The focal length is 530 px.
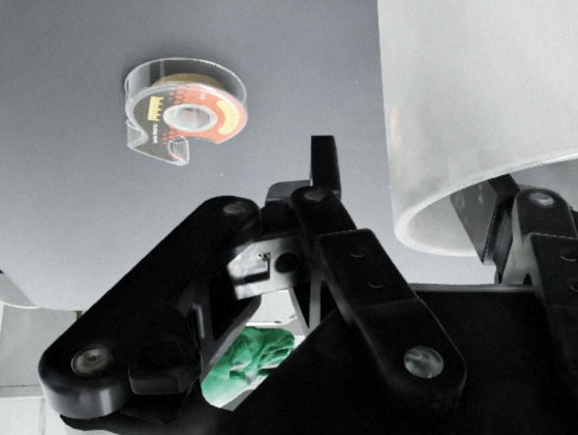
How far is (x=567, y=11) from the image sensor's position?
127 mm

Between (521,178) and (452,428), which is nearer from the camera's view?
(452,428)

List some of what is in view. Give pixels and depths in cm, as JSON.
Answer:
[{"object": "clear tape dispenser", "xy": [215, 108], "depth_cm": 29.5}]

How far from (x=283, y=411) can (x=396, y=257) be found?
60.8cm

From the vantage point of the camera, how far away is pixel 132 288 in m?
0.093

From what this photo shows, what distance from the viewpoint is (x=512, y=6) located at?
132 millimetres

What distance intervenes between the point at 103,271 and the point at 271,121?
0.395 m

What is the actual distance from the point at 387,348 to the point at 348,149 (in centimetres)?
31.9

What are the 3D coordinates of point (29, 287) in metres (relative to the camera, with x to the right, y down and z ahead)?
(-0.337, 0.091, 0.699)

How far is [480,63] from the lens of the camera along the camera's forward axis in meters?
0.131

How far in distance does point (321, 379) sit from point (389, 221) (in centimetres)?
46.7

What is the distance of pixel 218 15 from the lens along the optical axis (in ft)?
0.819

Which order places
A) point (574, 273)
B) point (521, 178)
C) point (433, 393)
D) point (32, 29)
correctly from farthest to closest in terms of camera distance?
point (32, 29)
point (521, 178)
point (574, 273)
point (433, 393)

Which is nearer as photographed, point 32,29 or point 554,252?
point 554,252

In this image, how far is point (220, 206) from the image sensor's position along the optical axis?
0.118 m

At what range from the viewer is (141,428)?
0.260 feet

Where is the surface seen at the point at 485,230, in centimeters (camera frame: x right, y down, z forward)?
(5.2, 0.3, 13.9)

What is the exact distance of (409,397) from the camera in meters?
0.070
